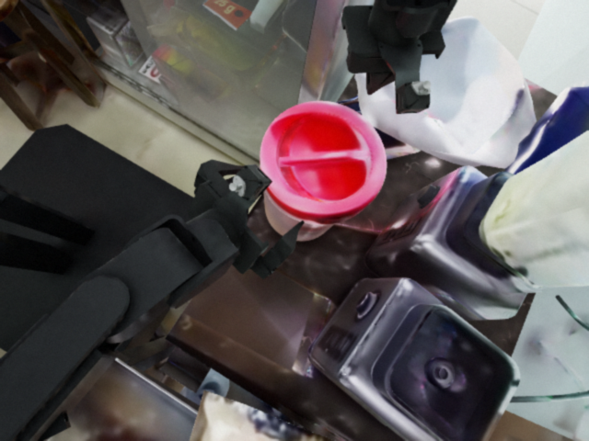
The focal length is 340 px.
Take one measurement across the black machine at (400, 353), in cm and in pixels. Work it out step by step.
Physical span ≈ 27.1 cm
Edges: (339, 305), (495, 428)
Span in pixels = √((495 - 339)² + (428 - 305)²) = 199 px
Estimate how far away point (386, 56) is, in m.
0.35
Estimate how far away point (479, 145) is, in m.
0.53
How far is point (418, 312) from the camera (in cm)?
40.8
